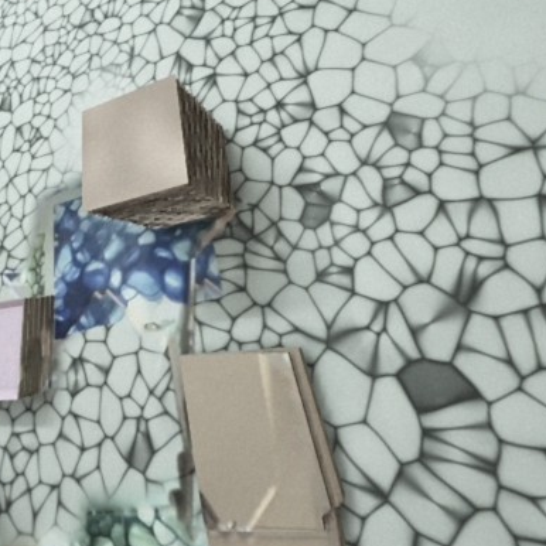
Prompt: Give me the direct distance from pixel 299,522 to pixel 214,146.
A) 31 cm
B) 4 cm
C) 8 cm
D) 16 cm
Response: A)

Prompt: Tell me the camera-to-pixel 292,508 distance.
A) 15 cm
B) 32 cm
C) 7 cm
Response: B)

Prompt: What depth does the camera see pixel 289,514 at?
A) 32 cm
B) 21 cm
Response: A)

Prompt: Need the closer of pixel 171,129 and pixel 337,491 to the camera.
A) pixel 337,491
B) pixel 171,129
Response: B)

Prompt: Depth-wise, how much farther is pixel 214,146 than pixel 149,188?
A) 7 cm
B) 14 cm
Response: A)

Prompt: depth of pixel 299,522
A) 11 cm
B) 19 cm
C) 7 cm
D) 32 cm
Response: D)

